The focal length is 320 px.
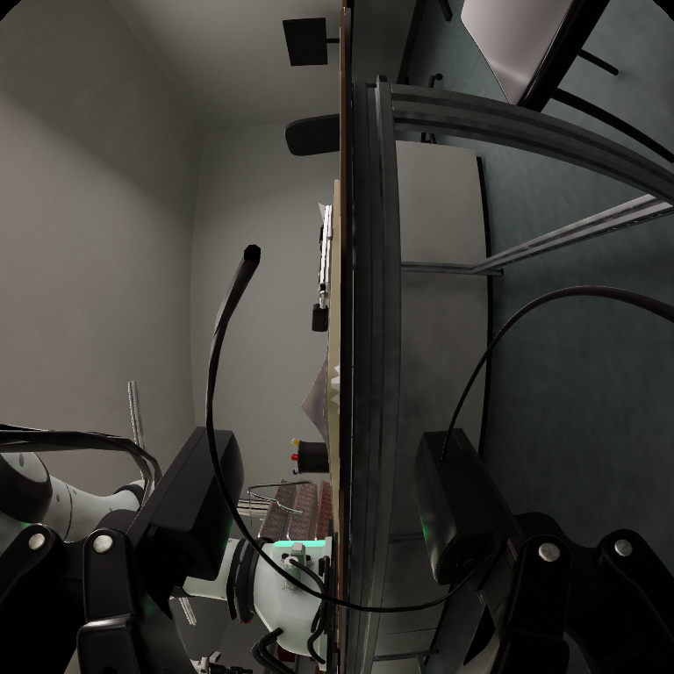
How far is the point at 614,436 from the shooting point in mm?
599

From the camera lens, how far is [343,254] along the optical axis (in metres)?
0.171

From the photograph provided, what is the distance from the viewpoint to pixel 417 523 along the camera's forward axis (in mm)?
1440

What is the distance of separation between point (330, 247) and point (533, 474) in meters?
1.252

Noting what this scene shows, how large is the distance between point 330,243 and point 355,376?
0.437 feet

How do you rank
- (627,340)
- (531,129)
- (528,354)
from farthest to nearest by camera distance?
(528,354), (627,340), (531,129)

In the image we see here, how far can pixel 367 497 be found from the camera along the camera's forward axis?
0.279 meters

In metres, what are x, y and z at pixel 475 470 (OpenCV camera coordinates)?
(0.036, 0.035, 0.073)

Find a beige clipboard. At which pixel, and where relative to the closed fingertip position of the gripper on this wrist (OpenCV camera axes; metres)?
[328, 244], offset (-0.002, -0.089, 0.070)

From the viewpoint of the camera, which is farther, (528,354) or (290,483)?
(528,354)

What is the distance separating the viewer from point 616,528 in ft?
1.654

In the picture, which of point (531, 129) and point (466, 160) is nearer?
point (531, 129)

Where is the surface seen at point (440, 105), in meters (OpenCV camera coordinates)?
(0.107, -0.239, 0.257)

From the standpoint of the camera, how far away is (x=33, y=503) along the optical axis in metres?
0.156

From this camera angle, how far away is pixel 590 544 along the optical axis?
0.585 metres

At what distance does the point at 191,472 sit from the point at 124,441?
14.0cm

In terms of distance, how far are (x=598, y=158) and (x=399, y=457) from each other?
1.409 metres

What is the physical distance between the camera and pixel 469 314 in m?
1.381
